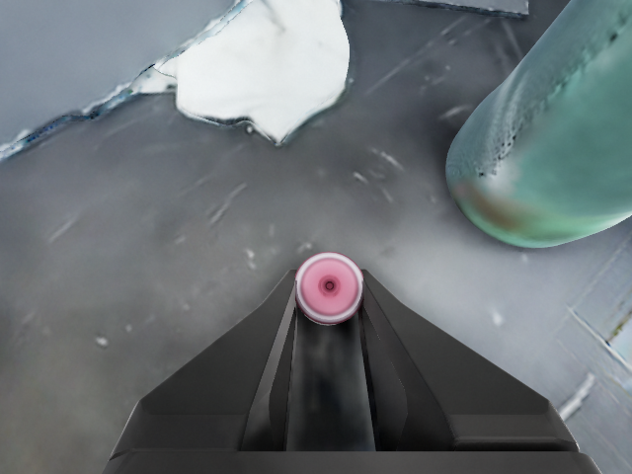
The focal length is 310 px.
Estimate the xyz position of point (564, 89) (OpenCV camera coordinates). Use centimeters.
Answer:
(6.4, -3.8, 8.0)

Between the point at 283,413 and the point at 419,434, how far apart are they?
0.160 ft

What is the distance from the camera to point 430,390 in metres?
0.05

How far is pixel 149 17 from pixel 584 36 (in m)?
0.18

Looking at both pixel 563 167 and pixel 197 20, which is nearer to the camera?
pixel 563 167

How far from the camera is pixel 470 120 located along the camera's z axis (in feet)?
0.41

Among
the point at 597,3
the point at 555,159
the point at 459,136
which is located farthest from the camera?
the point at 459,136

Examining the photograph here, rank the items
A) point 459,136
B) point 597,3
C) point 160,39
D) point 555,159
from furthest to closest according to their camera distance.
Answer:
point 160,39, point 459,136, point 555,159, point 597,3

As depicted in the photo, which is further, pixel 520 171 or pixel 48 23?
pixel 48 23

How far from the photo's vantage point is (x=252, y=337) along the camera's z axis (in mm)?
70

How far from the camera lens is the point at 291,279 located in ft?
0.35

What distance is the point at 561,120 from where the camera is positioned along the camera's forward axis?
3.29 inches

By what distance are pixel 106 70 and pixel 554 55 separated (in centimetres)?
18.5

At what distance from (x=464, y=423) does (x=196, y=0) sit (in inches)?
7.75

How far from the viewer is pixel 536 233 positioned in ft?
0.39

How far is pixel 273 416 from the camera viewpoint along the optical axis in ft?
0.31

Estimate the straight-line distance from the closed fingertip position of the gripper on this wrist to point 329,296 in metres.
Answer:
0.02

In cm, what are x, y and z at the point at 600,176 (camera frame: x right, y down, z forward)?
(7.8, -1.7, 8.5)

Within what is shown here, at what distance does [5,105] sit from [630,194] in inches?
9.79

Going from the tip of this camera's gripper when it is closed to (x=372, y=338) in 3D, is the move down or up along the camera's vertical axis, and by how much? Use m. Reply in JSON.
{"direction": "down", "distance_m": 0.017}

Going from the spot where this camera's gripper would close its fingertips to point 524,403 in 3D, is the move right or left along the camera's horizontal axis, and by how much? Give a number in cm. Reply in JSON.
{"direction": "right", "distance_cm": 2.9}

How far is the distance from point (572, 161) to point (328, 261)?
77mm

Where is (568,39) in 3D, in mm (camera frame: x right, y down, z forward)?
(64, -50, 78)

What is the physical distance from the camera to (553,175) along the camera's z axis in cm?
9.4

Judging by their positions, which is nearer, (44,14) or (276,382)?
(276,382)

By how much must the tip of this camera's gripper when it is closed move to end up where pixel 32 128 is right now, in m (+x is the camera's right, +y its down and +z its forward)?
(-0.140, -0.069, 0.024)

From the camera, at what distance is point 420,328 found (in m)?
0.07
